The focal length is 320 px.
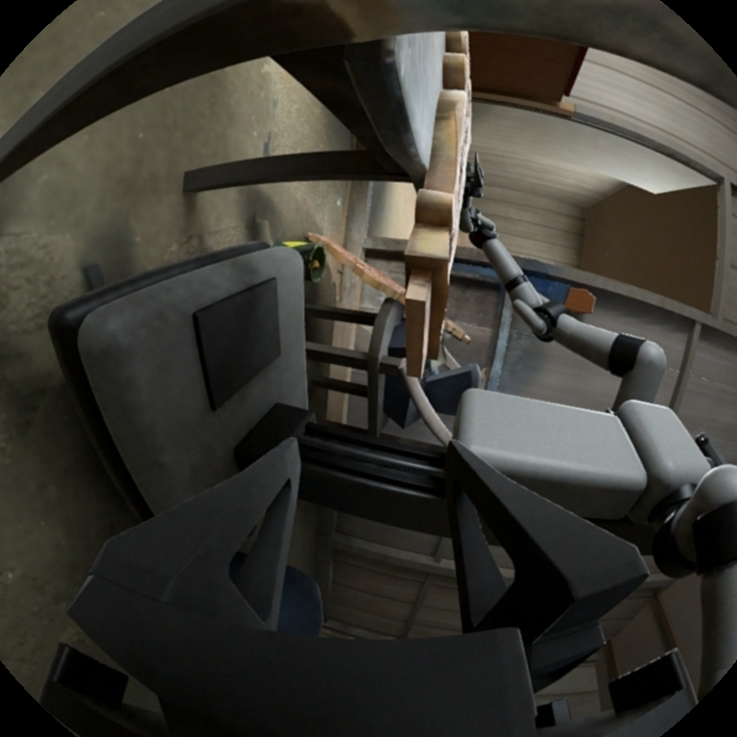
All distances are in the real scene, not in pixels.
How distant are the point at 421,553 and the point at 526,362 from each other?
4.080 ft

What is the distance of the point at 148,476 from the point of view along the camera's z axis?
1.086 feet

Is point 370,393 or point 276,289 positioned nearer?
point 276,289

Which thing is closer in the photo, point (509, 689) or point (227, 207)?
point (509, 689)

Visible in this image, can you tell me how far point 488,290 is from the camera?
4.129 ft

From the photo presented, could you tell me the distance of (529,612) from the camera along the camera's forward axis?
44mm

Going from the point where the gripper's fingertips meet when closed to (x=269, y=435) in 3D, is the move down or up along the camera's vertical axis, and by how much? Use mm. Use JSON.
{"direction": "down", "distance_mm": 84}

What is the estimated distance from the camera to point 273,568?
8.2cm

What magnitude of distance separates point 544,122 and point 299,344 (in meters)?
1.52

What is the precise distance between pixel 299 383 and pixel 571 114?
156.2cm

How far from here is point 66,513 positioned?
330mm

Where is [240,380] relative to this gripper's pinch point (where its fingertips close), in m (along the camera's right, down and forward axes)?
(-0.200, -0.012, 0.363)

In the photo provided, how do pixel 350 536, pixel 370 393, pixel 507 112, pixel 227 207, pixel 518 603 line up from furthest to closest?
pixel 350 536
pixel 507 112
pixel 370 393
pixel 227 207
pixel 518 603

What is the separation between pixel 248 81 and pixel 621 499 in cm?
105.0

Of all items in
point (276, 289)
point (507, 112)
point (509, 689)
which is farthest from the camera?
point (507, 112)

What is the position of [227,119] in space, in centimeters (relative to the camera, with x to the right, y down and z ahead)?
(-29.9, -53.0, 50.1)

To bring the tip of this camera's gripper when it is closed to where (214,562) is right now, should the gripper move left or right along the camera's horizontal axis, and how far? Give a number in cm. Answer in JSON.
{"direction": "left", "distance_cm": 3.0}

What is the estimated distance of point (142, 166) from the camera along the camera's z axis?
14.49 inches

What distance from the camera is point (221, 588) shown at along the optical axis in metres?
0.05

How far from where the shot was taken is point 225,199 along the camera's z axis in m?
0.59

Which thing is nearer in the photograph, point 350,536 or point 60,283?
point 60,283

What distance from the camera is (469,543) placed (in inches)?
3.43

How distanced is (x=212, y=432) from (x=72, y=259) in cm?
34.1

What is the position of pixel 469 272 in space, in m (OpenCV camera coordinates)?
(0.401, -0.382, 1.203)

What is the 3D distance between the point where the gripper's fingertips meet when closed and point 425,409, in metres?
0.75

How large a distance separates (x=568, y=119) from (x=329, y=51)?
1.55m

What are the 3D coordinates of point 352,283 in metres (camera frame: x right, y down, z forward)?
(-0.067, -0.361, 1.346)
